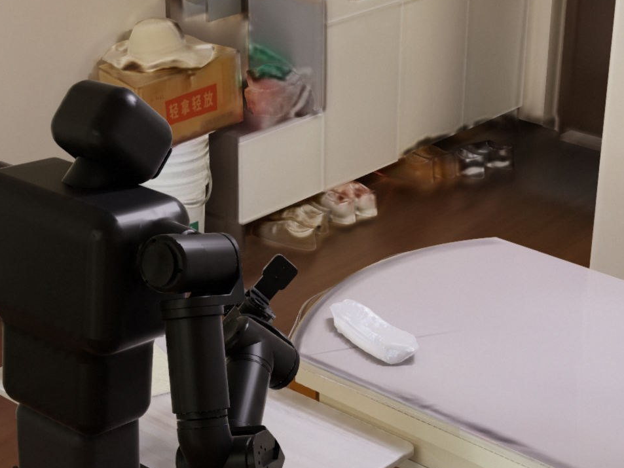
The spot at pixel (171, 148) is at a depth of 2.31 m.
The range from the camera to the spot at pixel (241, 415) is 2.25 m.
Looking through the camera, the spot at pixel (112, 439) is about 2.35 m away.
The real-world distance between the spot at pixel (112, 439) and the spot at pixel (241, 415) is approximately 0.24 m.
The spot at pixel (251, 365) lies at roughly 2.31 m from the camera.
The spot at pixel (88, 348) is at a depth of 2.19 m.
